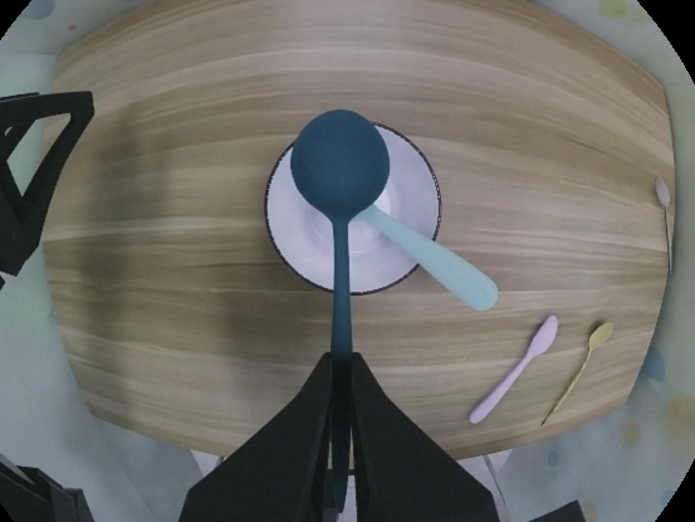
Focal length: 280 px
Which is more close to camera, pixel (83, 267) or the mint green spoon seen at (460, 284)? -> the mint green spoon seen at (460, 284)
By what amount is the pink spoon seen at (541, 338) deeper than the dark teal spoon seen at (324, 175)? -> 13.4 cm
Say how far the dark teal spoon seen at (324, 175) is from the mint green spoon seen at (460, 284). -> 10.3 cm
